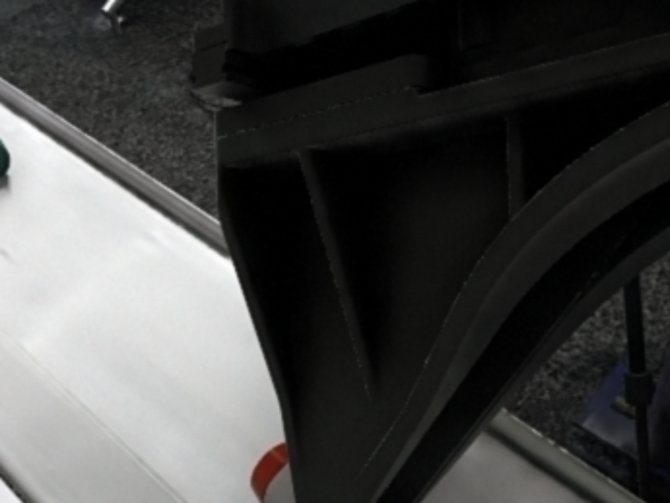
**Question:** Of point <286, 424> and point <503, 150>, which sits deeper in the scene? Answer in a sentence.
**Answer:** Of point <286, 424> and point <503, 150>, the one sitting further away is point <286, 424>.

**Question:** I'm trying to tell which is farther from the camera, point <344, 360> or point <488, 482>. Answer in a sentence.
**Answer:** Of point <344, 360> and point <488, 482>, the camera is farther from point <488, 482>.

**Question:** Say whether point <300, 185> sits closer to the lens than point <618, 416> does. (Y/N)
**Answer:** Y

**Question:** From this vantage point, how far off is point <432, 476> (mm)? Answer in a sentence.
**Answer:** The distance between the lens and point <432, 476> is 184 millimetres.

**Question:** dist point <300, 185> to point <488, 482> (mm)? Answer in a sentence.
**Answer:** The real-world distance between point <300, 185> and point <488, 482> is approximately 92 millimetres.

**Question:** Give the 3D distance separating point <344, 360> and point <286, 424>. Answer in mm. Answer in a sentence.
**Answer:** Going straight from point <344, 360> to point <286, 424> covers 20 millimetres.

